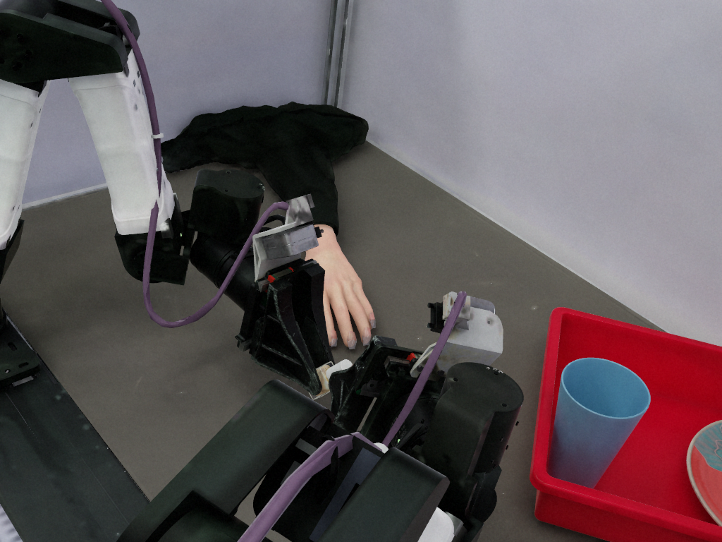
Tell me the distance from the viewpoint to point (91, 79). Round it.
74 cm
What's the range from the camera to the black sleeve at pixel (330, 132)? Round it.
138 cm
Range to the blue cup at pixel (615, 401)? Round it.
86 cm
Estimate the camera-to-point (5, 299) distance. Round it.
102 cm
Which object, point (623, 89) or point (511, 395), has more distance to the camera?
Point (623, 89)
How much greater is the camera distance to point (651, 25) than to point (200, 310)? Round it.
24 cm
